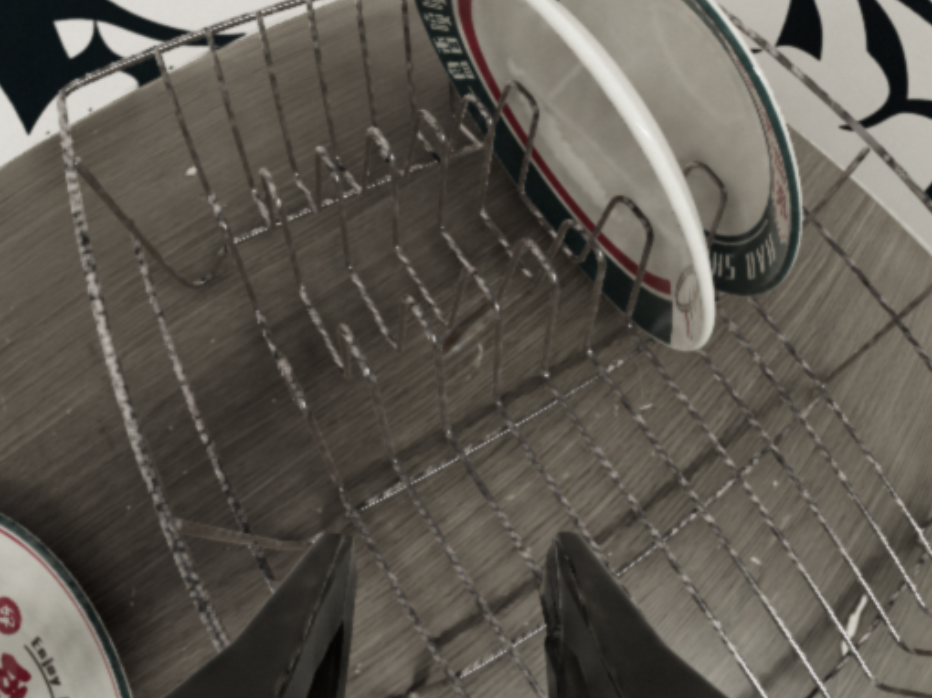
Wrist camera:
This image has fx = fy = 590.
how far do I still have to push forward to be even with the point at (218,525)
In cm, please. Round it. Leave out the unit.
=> 10
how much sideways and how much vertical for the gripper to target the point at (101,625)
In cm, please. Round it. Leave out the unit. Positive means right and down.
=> (-14, 12)
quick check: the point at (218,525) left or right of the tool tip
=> left
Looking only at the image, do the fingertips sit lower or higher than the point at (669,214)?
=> lower
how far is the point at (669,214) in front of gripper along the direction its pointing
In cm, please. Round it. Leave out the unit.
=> 14
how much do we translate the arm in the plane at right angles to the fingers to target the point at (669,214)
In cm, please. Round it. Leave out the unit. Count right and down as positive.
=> (8, -2)
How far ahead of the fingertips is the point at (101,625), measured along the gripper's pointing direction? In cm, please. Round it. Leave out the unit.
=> 4
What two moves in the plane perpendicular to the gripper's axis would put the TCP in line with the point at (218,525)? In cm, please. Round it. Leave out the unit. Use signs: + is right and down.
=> (-10, 12)
